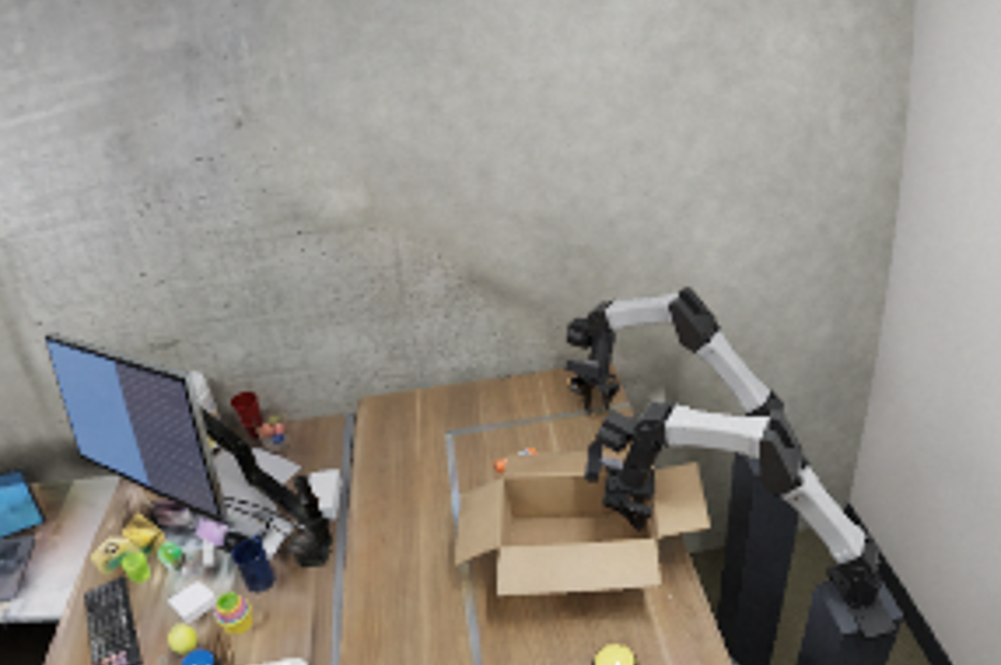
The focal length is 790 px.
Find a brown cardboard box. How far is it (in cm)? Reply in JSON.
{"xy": [516, 512], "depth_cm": 170.9}
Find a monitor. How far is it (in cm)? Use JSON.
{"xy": [124, 414], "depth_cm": 168.3}
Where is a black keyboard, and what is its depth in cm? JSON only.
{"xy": [110, 628], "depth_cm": 149.6}
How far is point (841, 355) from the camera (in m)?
2.407
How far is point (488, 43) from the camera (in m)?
1.763
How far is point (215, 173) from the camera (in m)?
1.802
